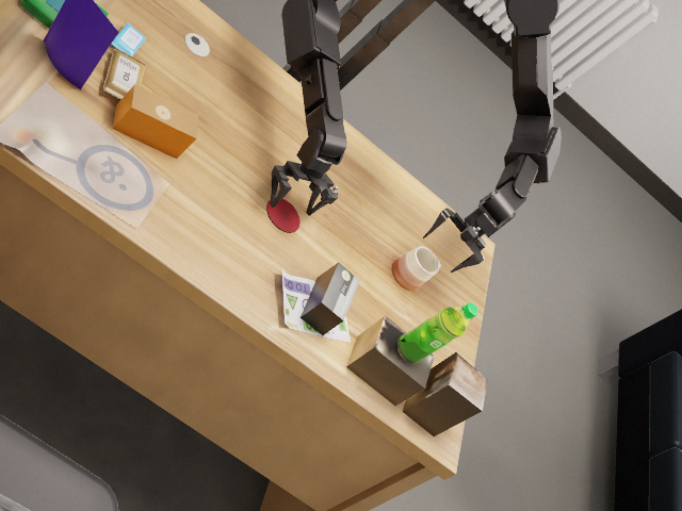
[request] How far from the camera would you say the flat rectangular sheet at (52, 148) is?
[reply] I'd say 1.98 metres.
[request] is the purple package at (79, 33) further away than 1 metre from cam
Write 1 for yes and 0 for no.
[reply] 1
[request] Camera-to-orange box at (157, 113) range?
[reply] The orange box at (157, 113) sits about 2.10 metres away.
